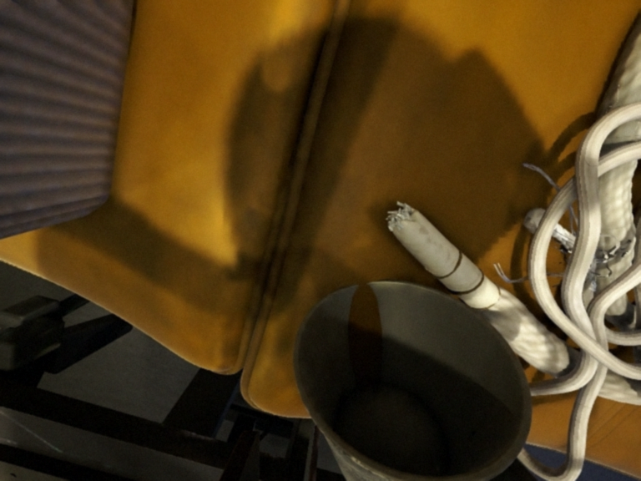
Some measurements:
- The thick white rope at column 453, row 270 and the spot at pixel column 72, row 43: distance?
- Approx. 16.0cm
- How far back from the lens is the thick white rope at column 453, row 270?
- Approx. 10.1cm
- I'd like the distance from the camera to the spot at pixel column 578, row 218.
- Approx. 9.5cm
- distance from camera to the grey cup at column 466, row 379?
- Approx. 10.1cm
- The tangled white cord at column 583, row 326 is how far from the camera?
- Approx. 11.1cm
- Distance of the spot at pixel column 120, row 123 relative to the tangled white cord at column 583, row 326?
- Approx. 23.3cm
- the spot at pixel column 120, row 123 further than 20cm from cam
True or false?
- False
